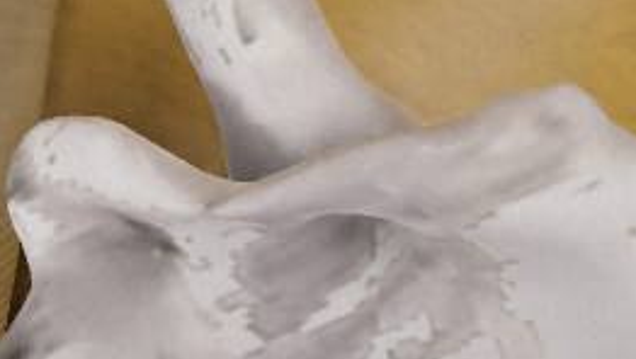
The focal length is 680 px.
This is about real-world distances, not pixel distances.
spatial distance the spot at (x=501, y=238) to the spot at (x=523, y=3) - 7.9 in
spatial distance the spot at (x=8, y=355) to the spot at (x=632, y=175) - 3.2 in
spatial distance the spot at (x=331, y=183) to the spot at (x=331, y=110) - 1.3 in
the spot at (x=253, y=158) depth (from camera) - 4.7 in
